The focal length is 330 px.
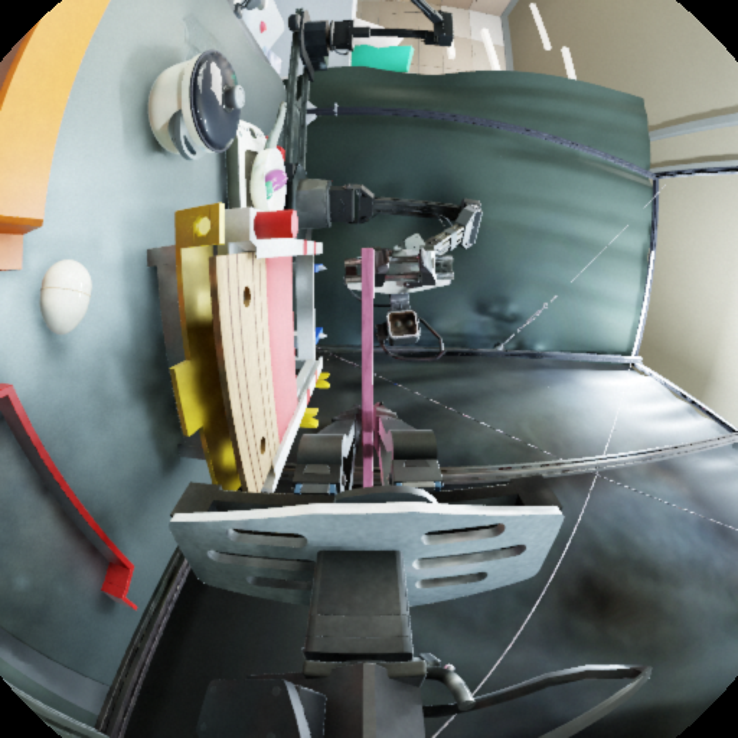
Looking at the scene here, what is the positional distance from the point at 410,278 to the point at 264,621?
456 mm

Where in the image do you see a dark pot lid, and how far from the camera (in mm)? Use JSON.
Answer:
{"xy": [212, 82], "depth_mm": 200}

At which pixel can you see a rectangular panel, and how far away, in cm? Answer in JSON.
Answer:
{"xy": [287, 401], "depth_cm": 39.6}

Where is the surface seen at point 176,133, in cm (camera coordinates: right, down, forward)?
(-17.1, -20.9, 20.6)

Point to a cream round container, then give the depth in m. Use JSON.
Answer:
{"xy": [182, 133], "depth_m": 0.209}

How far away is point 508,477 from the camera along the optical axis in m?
0.47

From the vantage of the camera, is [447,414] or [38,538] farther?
[447,414]

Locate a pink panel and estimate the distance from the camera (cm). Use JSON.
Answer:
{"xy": [369, 456], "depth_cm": 19.2}

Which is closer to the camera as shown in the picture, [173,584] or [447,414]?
[173,584]

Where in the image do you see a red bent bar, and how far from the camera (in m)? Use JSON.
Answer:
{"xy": [7, 408], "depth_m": 0.106}

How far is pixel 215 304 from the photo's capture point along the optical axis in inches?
7.76

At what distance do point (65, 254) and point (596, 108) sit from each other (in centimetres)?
144.5

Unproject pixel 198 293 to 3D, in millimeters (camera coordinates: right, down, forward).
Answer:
(-129, -57, 223)

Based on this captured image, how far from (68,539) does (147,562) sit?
0.12 metres

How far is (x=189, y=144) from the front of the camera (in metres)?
0.23

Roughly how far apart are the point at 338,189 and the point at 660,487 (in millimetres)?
940

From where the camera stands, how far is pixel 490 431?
2.047 ft

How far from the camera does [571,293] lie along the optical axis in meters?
0.96

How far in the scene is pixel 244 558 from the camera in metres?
0.11

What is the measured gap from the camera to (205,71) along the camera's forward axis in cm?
18.5

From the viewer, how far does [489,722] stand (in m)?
0.15

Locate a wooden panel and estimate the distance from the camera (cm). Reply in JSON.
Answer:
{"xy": [257, 411], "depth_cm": 28.2}

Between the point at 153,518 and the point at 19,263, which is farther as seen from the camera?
the point at 153,518
